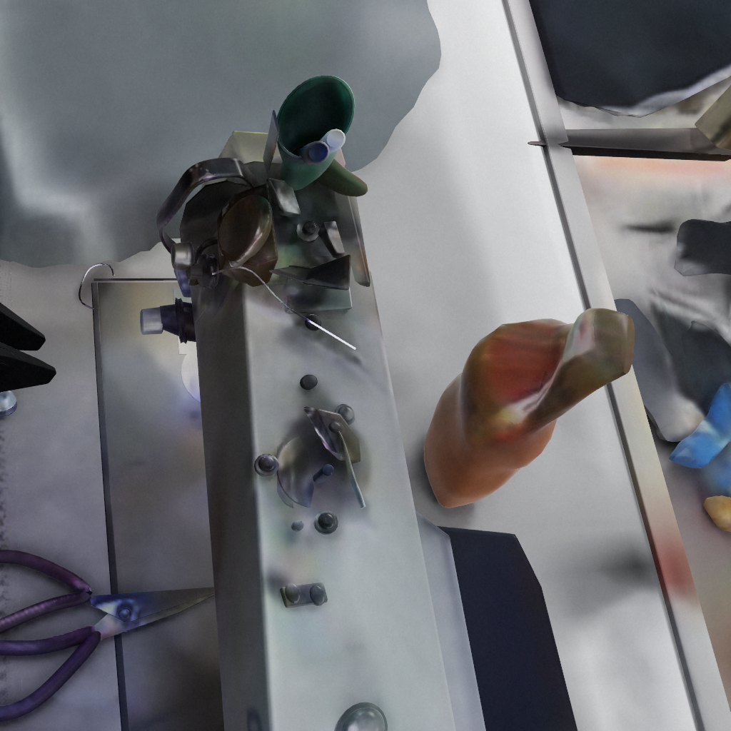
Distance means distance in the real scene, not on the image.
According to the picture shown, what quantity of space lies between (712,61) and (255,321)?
0.73 m

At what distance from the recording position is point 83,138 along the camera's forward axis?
2.506ft

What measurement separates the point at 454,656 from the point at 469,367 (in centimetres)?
21.1

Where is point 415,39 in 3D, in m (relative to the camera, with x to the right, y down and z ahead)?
(0.045, -0.293, 0.936)

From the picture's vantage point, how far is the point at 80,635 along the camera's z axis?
2.151 ft

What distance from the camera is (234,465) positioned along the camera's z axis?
0.53m

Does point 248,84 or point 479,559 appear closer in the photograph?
point 479,559

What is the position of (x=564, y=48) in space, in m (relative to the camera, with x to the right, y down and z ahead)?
(0.203, -0.323, 1.063)

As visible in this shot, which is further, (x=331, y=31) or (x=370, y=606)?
(x=331, y=31)

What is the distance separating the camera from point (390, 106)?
904 mm

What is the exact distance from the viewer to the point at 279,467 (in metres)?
0.52

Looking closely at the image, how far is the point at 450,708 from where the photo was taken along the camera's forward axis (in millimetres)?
490

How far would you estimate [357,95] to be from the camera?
34.26 inches

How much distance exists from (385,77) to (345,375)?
1.426 ft

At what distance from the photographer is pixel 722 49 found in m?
1.08

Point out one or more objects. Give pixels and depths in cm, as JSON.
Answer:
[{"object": "pole", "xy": [614, 142], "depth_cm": 100.6}, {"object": "dark blue pen", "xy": [320, 153], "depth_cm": 43.8}, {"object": "purple handled scissors", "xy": [130, 611], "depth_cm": 67.4}, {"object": "bright blue scrap", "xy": [711, 436], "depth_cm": 98.3}]

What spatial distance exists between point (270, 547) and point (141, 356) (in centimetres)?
30.5

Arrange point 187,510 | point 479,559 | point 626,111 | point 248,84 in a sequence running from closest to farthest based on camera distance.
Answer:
point 479,559
point 187,510
point 248,84
point 626,111
